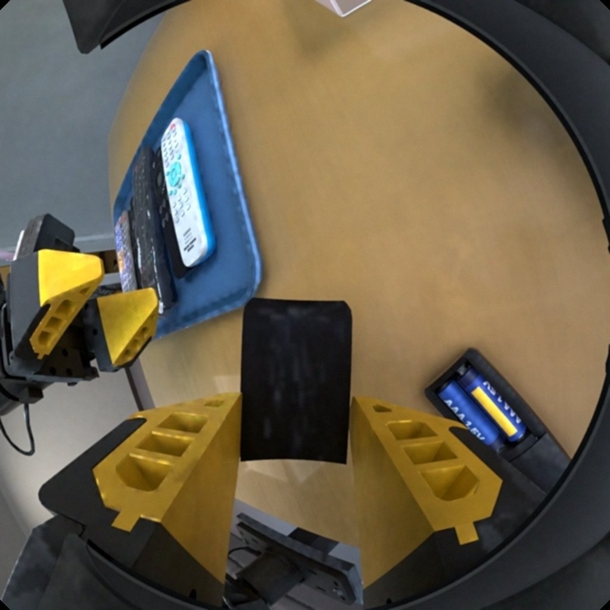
estimated depth of the black battery cover at (301, 393) (cm): 9.7
closest between point (331, 55) and the white remote at (192, 233): point (331, 55)
the blue battery at (464, 404) camera distance (cm): 11.6
depth of point (284, 174) (cm): 17.9
